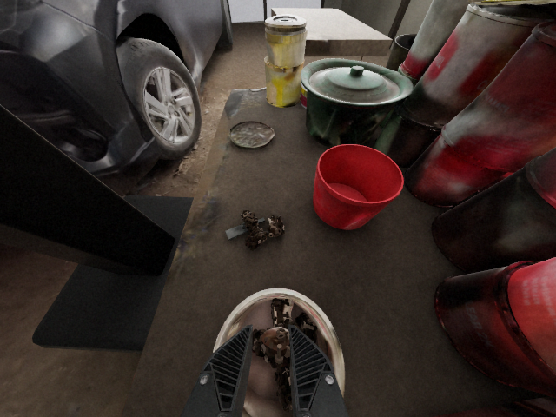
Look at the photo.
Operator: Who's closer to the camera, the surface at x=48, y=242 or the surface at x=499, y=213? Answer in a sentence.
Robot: The surface at x=499, y=213 is closer.
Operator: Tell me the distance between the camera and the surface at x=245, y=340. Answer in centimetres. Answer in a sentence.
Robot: That's 12.5 centimeters.
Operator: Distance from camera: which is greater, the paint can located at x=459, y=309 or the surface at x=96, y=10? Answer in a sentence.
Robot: The surface at x=96, y=10 is further away.
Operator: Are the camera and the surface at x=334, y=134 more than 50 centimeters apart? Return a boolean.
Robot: False
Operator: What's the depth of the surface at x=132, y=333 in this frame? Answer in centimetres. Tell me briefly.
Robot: Depth: 51.8 centimeters.
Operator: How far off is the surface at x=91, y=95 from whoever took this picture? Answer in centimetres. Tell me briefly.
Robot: About 62.8 centimeters from the camera.
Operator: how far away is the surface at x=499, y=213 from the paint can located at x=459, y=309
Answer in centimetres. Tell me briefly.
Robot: Straight line: 11.4 centimeters.
